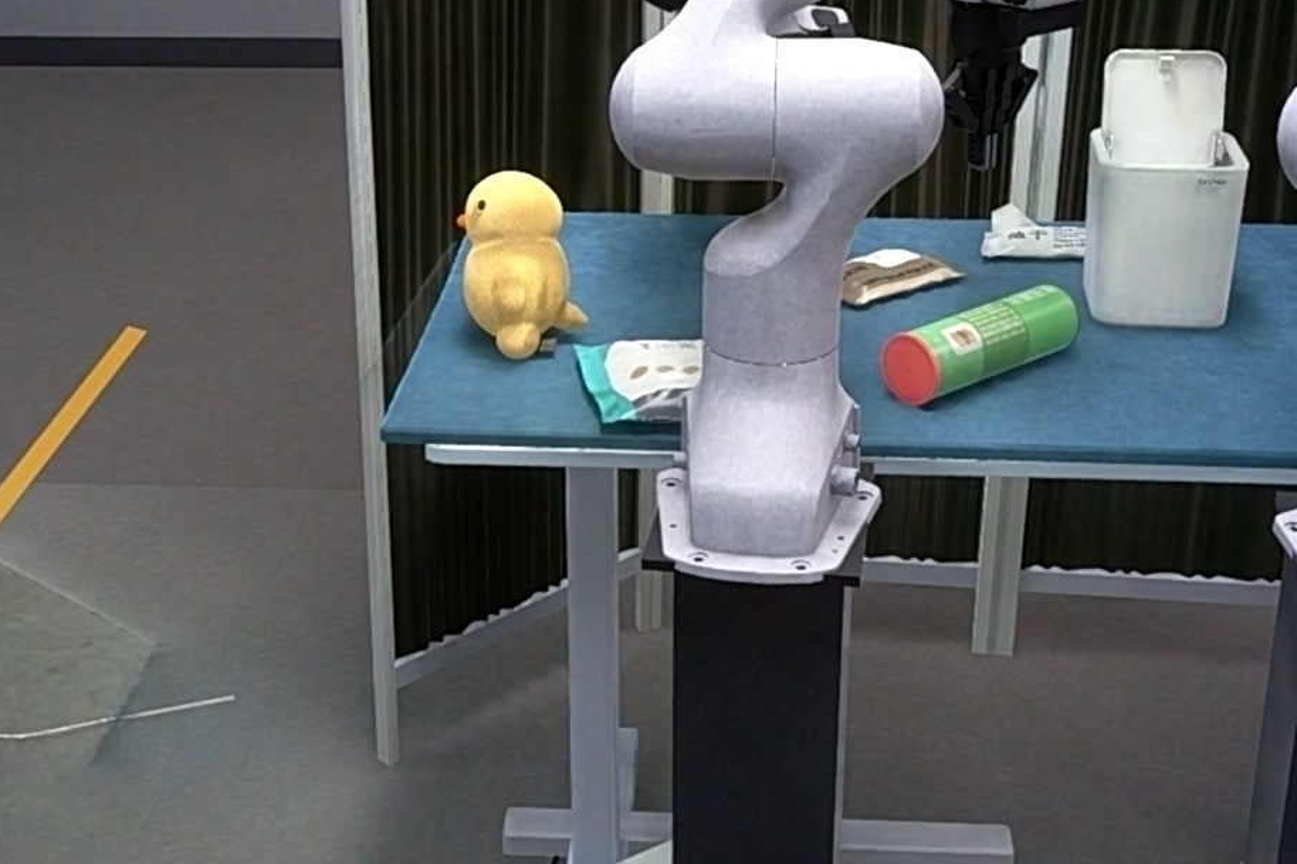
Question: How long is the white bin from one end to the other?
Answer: 0.28 metres

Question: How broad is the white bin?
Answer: 0.15 metres

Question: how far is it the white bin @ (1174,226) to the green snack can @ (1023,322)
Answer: 0.21 metres

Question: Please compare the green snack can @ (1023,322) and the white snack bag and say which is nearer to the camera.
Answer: the green snack can

